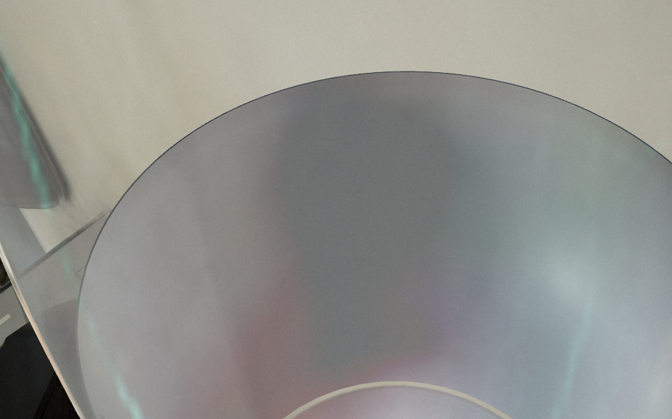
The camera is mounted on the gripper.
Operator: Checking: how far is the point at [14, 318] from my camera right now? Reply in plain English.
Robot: The z-distance from the camera to the point at [14, 318] is 56.3 centimetres.
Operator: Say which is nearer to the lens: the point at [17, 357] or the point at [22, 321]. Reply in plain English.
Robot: For the point at [17, 357] versus the point at [22, 321], closer to the camera is the point at [17, 357].
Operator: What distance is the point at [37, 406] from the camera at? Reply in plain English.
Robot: The depth at the point at [37, 406] is 6.7 centimetres.
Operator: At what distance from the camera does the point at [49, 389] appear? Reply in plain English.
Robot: The depth at the point at [49, 389] is 6.9 centimetres.
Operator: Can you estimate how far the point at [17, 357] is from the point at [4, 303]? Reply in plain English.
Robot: The real-world distance between the point at [4, 303] and the point at [17, 357] is approximately 53.6 centimetres.
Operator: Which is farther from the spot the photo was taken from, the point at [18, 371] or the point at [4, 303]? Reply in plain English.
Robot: Of the two, the point at [18, 371] and the point at [4, 303], the farther is the point at [4, 303].
